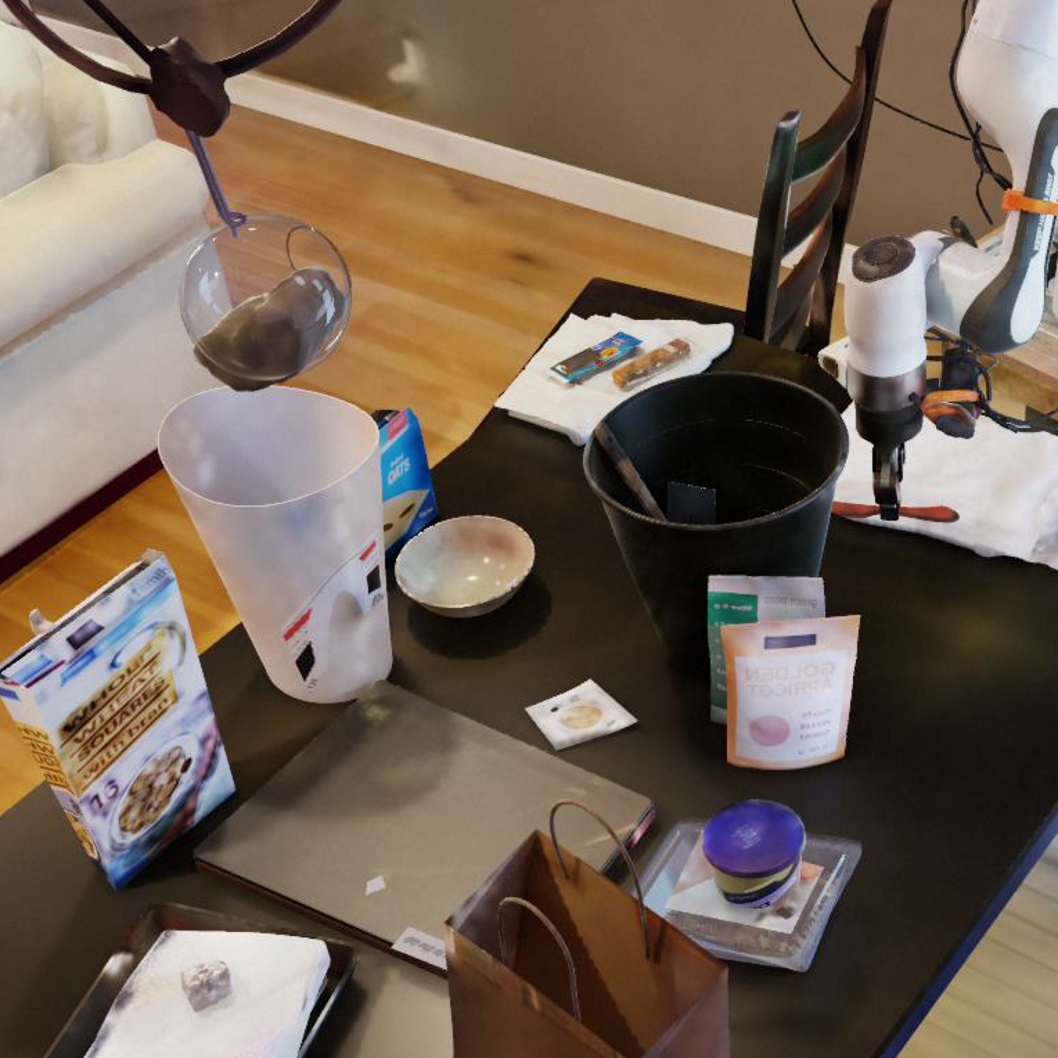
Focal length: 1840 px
Operator: Which of the two, the brown paper bag at <524, 960> or the tall white container at <295, 561>, is further from the camera?
Robot: tall white container
Operator: Could you tell me the width of the cereal box at <119, 740>? Give it in centimetres. Digits only.
Robot: 18
